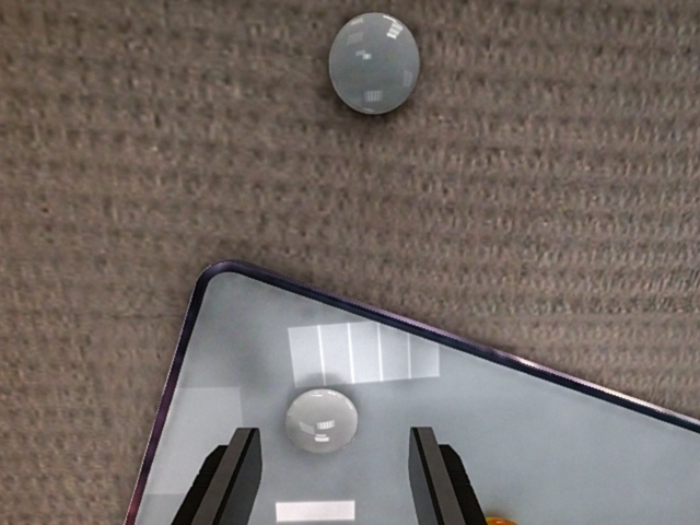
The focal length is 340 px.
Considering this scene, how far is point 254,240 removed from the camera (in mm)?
129

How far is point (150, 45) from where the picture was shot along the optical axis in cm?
11.2

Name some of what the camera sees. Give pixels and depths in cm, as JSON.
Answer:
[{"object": "whitish domed disc", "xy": [315, 413], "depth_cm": 13.2}]

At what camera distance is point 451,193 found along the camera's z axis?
5.01 inches

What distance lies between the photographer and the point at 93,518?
16.0 cm

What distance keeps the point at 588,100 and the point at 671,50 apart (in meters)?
0.030

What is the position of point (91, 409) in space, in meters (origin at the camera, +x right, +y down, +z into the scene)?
(-0.110, 0.063, 0.146)

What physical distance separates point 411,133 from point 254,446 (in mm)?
119

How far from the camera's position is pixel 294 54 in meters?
0.114

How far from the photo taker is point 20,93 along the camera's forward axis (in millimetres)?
115

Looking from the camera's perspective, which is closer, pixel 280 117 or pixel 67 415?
pixel 280 117

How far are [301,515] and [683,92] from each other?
229 millimetres

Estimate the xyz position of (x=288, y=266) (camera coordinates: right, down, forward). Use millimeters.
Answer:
(-24, 1, 132)

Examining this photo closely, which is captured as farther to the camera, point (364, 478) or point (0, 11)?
point (364, 478)

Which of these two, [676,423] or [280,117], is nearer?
[280,117]

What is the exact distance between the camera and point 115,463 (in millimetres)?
153

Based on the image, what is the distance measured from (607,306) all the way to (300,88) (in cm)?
14.8

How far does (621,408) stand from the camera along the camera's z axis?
0.148 m
